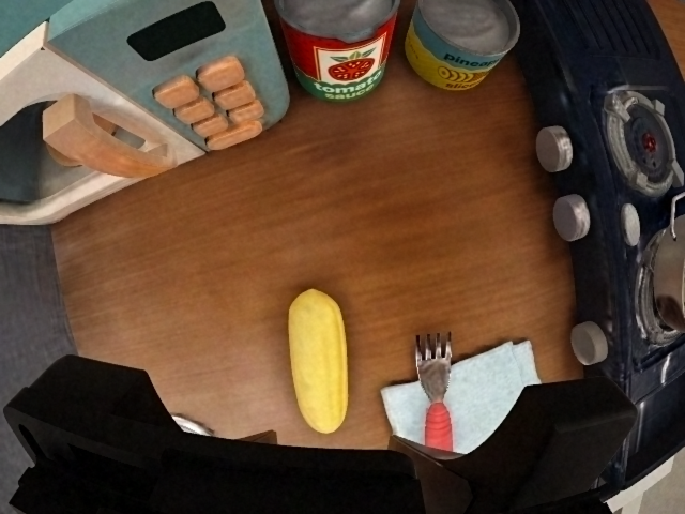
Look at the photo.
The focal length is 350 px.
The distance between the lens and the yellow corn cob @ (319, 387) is 19 cm.
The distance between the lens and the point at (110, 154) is 12 cm.
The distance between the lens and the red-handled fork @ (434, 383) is 21 cm.
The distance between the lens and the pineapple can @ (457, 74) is 19 cm.
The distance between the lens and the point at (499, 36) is 17 cm.
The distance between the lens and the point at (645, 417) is 21 cm.
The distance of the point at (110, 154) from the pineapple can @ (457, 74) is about 19 cm.
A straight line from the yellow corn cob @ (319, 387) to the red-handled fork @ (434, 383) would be 8 cm long.
